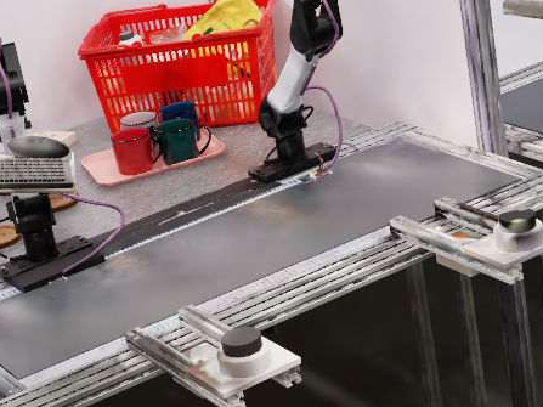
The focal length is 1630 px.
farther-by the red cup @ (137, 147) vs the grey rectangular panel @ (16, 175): 1.0 m
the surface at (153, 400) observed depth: 4.3 m
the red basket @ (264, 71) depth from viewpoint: 3.9 m
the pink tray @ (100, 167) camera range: 3.8 m
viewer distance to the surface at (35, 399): 2.8 m
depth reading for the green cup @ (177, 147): 3.7 m
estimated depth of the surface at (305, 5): 3.3 m
